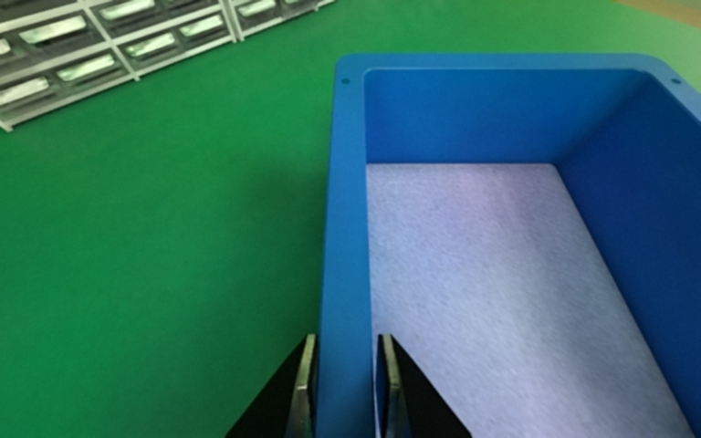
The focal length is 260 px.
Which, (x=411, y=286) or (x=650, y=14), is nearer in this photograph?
(x=411, y=286)

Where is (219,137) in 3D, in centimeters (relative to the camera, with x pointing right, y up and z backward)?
(-16.3, 10.2, -32.9)

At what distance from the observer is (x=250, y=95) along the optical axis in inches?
14.63

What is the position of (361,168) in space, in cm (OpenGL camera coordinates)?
(0.6, 2.7, -13.8)

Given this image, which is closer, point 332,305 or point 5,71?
point 332,305

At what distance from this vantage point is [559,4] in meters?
0.51

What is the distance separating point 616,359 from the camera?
175 mm

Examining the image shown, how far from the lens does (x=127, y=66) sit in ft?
1.22

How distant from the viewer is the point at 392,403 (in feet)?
0.28

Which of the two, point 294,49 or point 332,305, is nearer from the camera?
point 332,305

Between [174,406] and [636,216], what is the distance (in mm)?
359

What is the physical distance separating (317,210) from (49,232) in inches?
10.45

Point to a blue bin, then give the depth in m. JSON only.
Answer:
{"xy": [611, 103], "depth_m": 0.206}

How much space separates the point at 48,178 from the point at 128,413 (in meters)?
0.28

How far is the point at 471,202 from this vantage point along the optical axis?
24.0 cm

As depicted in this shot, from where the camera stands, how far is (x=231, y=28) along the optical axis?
1.403 feet

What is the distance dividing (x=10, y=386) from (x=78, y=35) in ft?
1.25

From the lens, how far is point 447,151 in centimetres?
25.1
